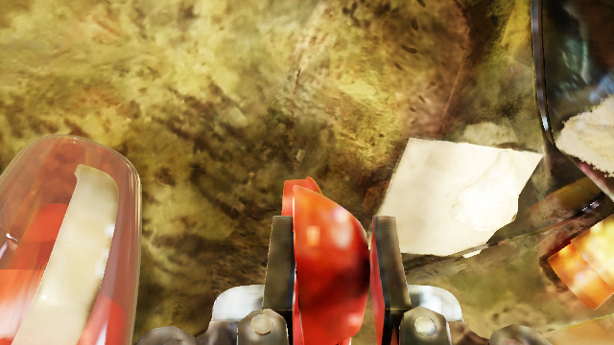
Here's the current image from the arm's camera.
Query: Which has the larger distance to the camera, the paper towel at column 435, row 225 or the spot at pixel column 267, row 280? Reply in plain English.
Result: The paper towel at column 435, row 225, by depth.
Query: Which has the larger distance to the camera, the spot at pixel column 587, row 153 or the orange cup at column 582, row 272? Reply in plain English.
Result: The orange cup at column 582, row 272, by depth.
Query: Which has the larger distance to the camera, the spot at pixel column 533, row 165 or the spot at pixel column 312, row 284? Reply in plain English.
Result: The spot at pixel column 533, row 165, by depth.
Query: Which has the larger distance to the camera, the spot at pixel column 92, row 188 or the spot at pixel column 63, row 335? Reply in plain English.
Result: The spot at pixel column 92, row 188, by depth.
Query: Tell me the distance from the viewpoint to the spot at pixel column 612, row 17. Reply in plain English.
Result: It's 0.388 meters away.
Query: How long would a straight line from the paper towel at column 435, row 225 to the spot at pixel column 63, row 335 be? Reply in plain English.
Result: Roughly 0.424 meters in a straight line.
